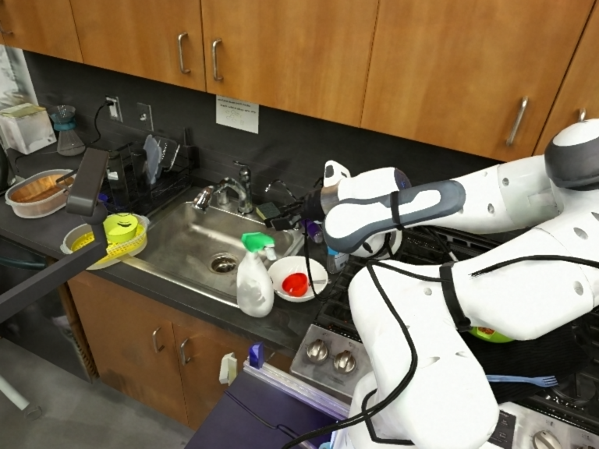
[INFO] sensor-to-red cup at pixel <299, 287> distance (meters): 1.32
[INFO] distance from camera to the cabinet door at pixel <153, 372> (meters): 1.64
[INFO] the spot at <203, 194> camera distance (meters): 1.38
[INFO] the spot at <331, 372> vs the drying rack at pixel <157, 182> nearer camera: spot at <331, 372>
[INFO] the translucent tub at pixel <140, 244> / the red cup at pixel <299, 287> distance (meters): 0.53
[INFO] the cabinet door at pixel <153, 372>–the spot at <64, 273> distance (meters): 1.11
